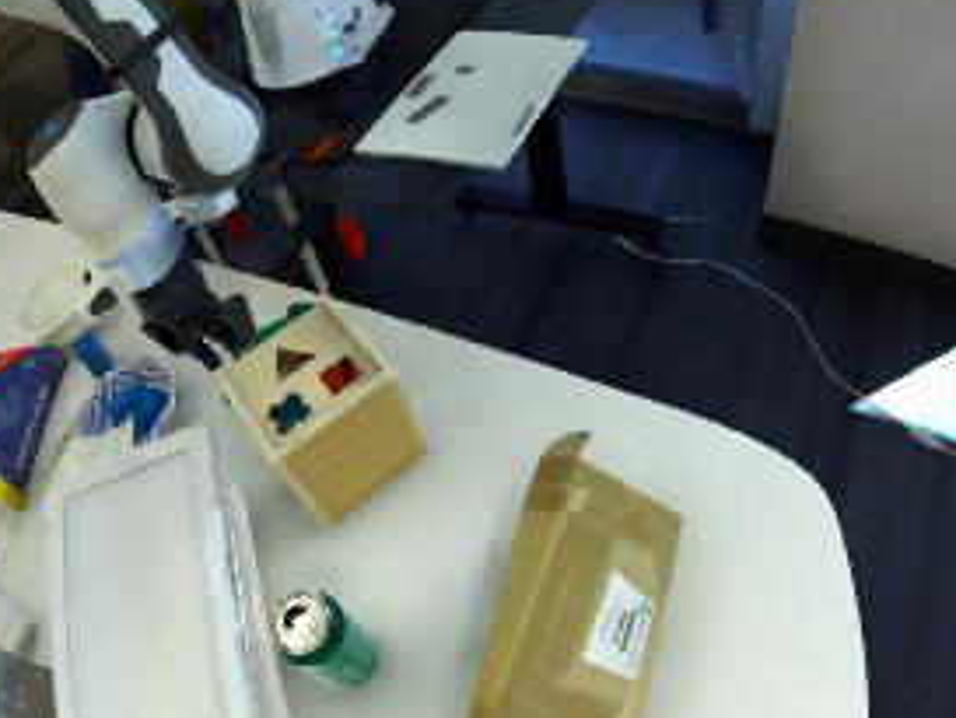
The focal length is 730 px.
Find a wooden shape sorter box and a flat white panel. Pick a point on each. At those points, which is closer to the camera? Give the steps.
Wooden shape sorter box: pixel (306, 460), depth ~ 62.8 cm
Flat white panel: pixel (439, 113), depth ~ 80.8 cm
Comparison: 62.8 < 80.8
Answer: wooden shape sorter box
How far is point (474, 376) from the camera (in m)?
0.804
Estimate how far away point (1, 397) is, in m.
0.800
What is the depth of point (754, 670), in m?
0.625
